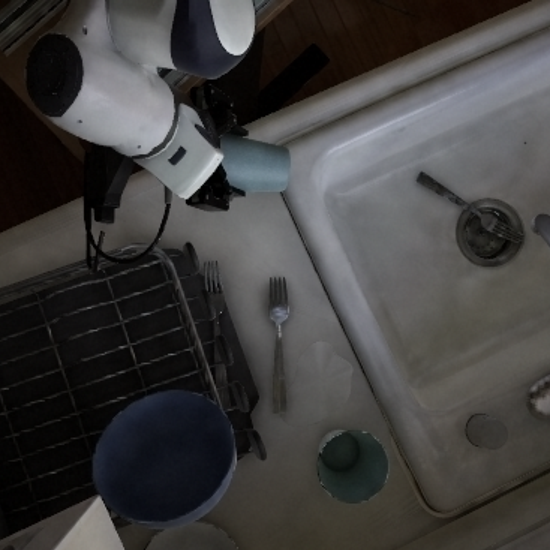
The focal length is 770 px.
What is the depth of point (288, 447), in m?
1.061
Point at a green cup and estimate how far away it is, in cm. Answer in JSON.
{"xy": [346, 451], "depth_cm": 106.2}
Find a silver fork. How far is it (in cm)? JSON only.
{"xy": [218, 304], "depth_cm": 104.1}
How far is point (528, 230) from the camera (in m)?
1.298
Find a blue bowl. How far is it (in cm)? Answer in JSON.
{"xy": [149, 450], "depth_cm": 97.0}
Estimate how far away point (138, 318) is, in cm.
103.4
